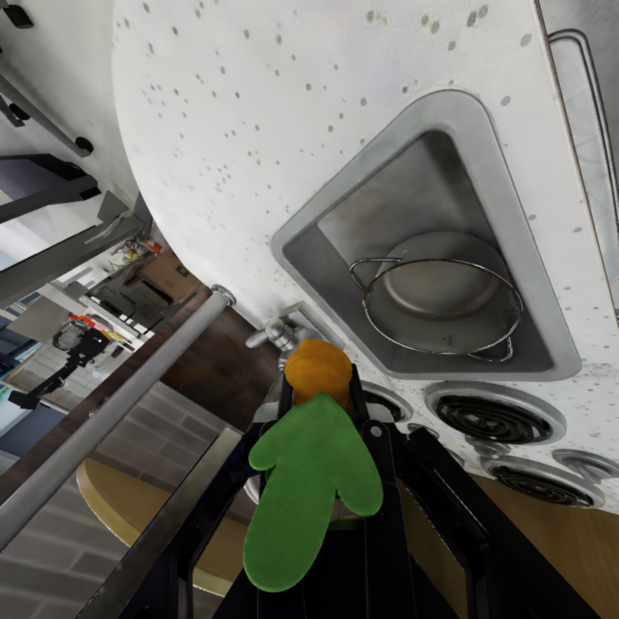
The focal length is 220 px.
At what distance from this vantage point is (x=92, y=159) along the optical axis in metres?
1.15

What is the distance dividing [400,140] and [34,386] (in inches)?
79.96

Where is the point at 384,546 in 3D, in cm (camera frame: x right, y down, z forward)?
(2.2, 6.9, 6.4)

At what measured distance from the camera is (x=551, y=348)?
0.17 m

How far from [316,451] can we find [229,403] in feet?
0.99

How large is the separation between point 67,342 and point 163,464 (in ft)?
5.65

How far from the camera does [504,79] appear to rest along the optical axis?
9.5 centimetres

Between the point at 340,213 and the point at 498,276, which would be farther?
the point at 340,213

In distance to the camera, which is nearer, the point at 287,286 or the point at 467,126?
the point at 467,126

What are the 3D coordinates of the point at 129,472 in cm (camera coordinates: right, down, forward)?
(-19.6, 17.8, 23.7)

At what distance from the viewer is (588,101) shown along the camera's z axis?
0.16 meters

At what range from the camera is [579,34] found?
149 millimetres

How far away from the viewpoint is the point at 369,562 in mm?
61

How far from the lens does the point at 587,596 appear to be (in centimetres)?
29.3

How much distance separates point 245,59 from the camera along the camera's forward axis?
5.03 inches

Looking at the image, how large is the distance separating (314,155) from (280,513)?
0.610 ft
